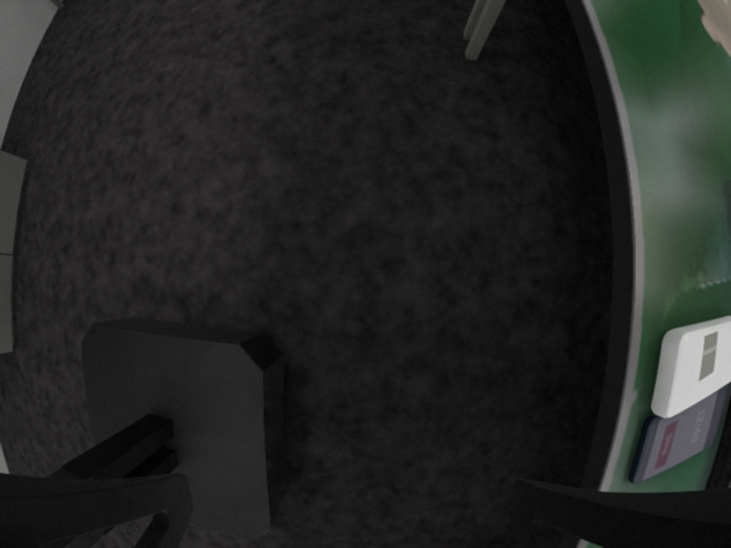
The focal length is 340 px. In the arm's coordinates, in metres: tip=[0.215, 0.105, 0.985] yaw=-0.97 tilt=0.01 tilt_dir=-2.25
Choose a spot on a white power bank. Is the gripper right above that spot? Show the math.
White power bank: at (688, 382)
Spot straight below the gripper: (362, 305)
Offset right in the image ≈ 0.304 m
Offset up in the image ≈ -0.030 m
Image right, in the arm's axes = (cos(yaw), sin(yaw)) = (cos(-0.97), sin(-0.97)) = (0.565, -0.825)
Image up, in the arm's axes = (-sin(yaw), cos(yaw)) = (0.825, 0.565)
Move = offset right × image right + offset up × image up = 0.304 × (0.565, -0.825) + (-0.030) × (0.825, 0.565) = (0.147, -0.268) m
Goal = tip + move = (0.215, 0.105) + (0.147, -0.268) = (0.362, -0.163) m
Distance to move = √(0.147² + (-0.268)²) = 0.306 m
Lined up (within 0.02 m)? 0.306 ≥ 0.02, so no
